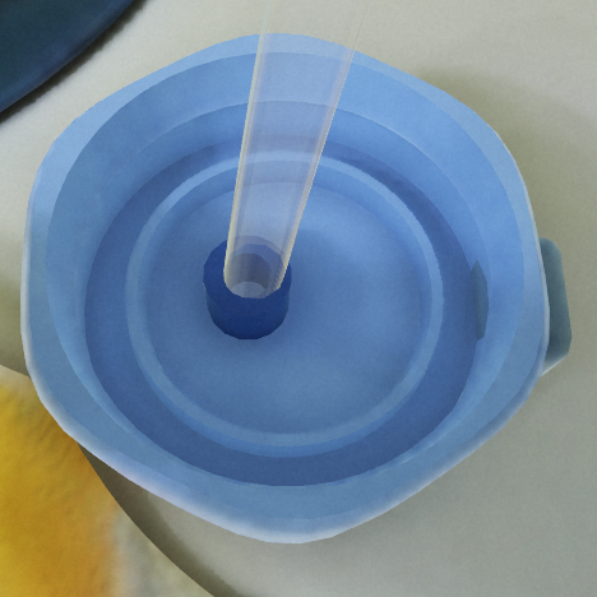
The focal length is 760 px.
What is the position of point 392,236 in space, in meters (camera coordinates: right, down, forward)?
(0.013, -0.009, 0.107)

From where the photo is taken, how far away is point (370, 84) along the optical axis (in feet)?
0.325

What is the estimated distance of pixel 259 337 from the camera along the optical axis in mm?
100

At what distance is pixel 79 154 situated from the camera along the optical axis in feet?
0.295

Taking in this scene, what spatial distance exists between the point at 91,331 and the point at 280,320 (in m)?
0.025

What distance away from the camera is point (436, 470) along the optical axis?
0.079 metres

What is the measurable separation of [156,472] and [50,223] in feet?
0.101

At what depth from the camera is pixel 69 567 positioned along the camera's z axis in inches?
4.00

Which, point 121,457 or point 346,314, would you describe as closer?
point 121,457

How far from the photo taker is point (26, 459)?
0.345 feet

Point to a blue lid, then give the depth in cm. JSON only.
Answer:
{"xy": [390, 259], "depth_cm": 10.6}

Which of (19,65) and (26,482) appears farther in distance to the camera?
(19,65)

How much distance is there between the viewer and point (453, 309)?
104 millimetres

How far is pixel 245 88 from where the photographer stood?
10.2 cm

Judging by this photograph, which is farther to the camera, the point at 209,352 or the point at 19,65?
the point at 19,65

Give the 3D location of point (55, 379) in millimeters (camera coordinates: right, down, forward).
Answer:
(-25, 9, 80)

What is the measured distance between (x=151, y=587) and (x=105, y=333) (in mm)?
37

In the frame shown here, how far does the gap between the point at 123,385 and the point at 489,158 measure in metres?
0.054
